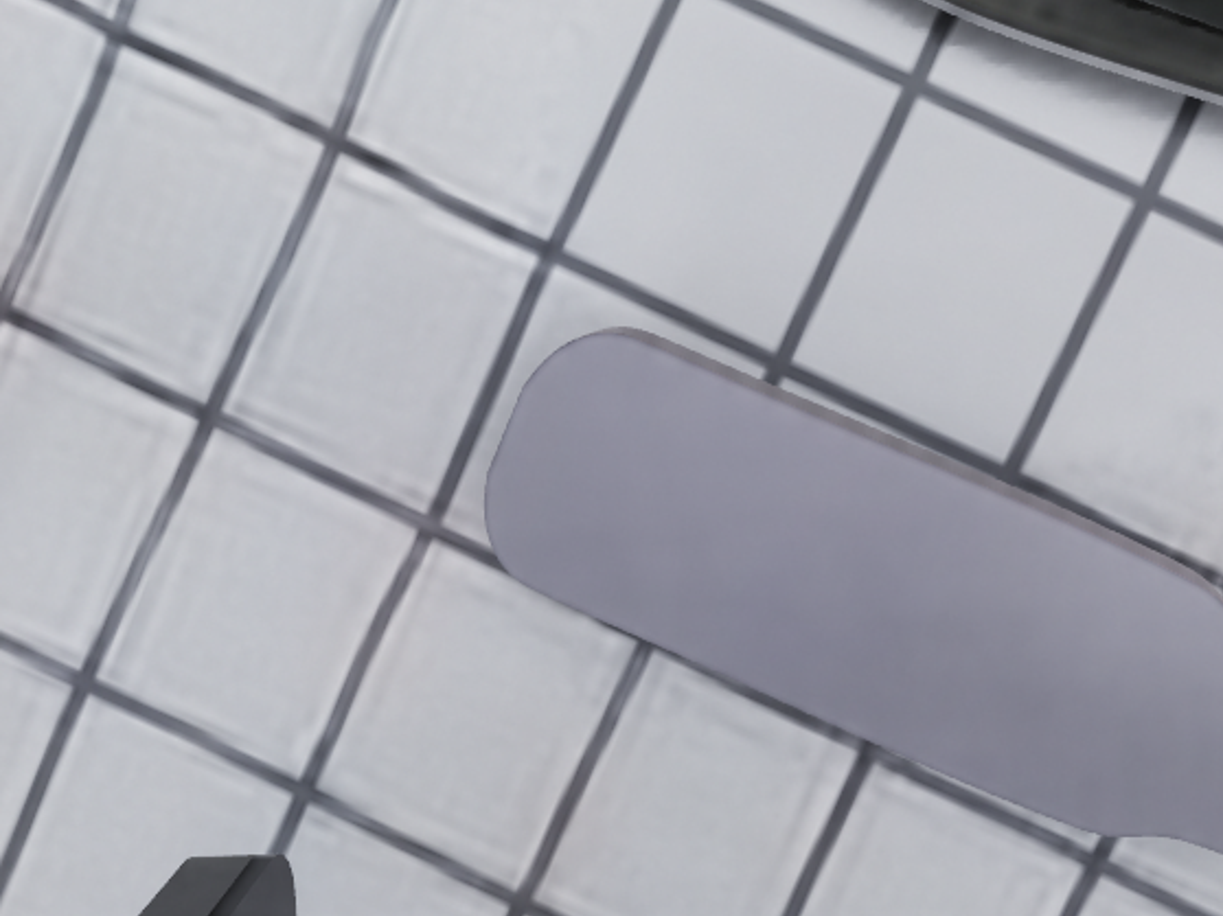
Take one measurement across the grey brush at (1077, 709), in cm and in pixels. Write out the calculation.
Actual size ≈ 3.7 cm
Opposite edges: (1034, 811), (1147, 547)
Size in pixels = √((1147 − 1034)² + (811 − 547)²) = 287 px
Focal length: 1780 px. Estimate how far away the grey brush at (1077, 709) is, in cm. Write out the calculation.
Depth = focal length × actual size / size in pixels = 1780 × 3.7 / 287 = 22.9 cm
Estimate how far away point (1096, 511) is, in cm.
26.9
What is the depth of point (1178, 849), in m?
0.271
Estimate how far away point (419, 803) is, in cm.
27.9
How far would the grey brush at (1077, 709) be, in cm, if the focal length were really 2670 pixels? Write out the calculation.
Depth = focal length × actual size / size in pixels = 2670 × 3.7 / 287 = 34.4 cm
